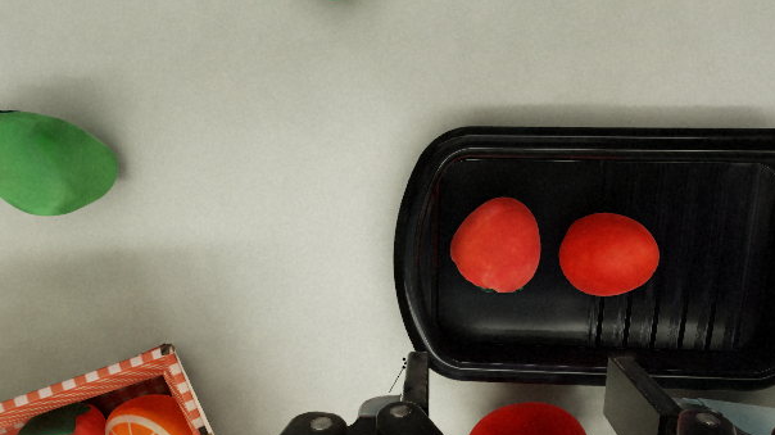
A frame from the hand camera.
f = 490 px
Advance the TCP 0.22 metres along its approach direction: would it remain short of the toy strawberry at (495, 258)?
no
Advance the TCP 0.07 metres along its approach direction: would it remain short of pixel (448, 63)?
yes
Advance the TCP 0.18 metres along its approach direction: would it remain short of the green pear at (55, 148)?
no
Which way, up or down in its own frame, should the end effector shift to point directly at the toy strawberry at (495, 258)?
up
